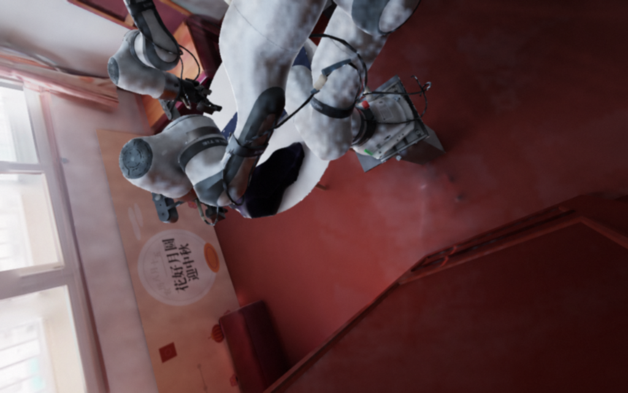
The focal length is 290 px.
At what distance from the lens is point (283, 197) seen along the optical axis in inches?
48.79

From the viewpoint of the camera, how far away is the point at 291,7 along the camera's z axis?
14.22 inches

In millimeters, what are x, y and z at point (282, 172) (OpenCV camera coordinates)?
(-125, -96, 1165)

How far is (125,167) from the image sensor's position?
491mm

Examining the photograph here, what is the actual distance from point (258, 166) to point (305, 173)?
18.8cm

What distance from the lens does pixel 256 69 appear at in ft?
1.328

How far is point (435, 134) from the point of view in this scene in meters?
1.545

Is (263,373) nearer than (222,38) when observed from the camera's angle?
No

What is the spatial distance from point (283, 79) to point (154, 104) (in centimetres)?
226.9

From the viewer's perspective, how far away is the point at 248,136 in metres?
0.451

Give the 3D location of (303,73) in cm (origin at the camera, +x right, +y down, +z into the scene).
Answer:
(-2.3, -28.4, 68.3)

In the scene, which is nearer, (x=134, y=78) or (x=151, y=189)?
(x=151, y=189)

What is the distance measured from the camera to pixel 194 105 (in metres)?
2.215

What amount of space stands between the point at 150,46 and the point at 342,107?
1.831ft

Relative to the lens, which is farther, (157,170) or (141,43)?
(141,43)

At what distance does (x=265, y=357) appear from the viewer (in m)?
2.079

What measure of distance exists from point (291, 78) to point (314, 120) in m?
0.133
